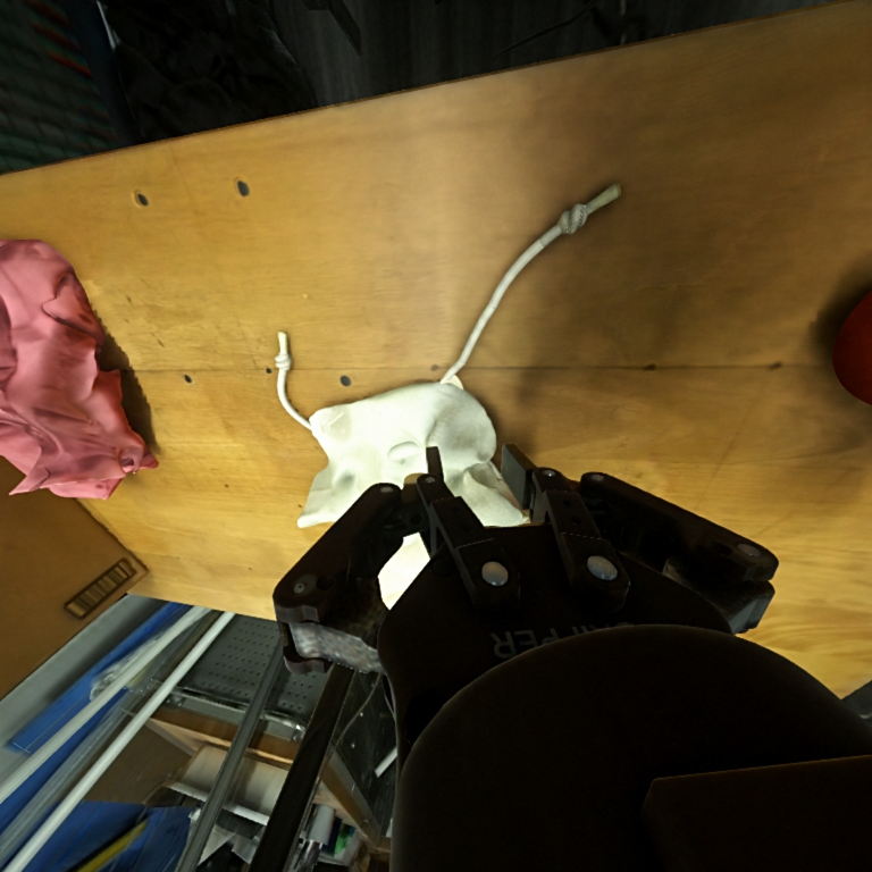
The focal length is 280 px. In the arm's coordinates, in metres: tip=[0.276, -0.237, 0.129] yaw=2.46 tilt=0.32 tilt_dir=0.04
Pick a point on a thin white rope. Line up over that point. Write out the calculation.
Thin white rope: pixel (569, 227)
Going straight down, the gripper lands at: (475, 424)
Gap right in the image: about 0.042 m
Gap up in the image: about 0.119 m
Image right, in the arm's axes = (cos(yaw), sin(yaw)) = (cos(2.46), sin(2.46)) = (-0.777, 0.630)
Image up, in the arm's axes = (-sin(yaw), cos(yaw)) = (-0.630, -0.777)
Move = gap right * image right + gap up * image up = 0.042 * (-0.777, 0.630) + 0.119 * (-0.630, -0.777) = (-0.108, -0.066) m
Target = tip + move = (0.276, -0.237) + (-0.108, -0.066) = (0.168, -0.303) m
Length of the move = sqrt((-0.108)^2 + (-0.066)^2) = 0.127 m
Already lined up (within 0.02 m)? 0.127 >= 0.02, so no
